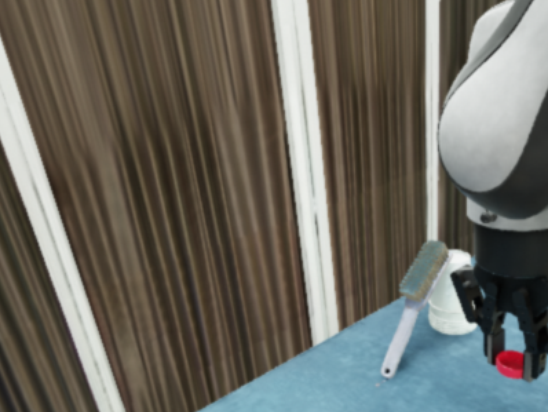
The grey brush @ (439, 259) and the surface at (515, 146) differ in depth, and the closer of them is the surface at (515, 146).
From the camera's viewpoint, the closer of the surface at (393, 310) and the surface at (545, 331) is the surface at (545, 331).
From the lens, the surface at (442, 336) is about 65.9 centimeters away.
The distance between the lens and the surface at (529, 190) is 23.9 centimeters.
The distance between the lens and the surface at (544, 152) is 22.5 centimeters.
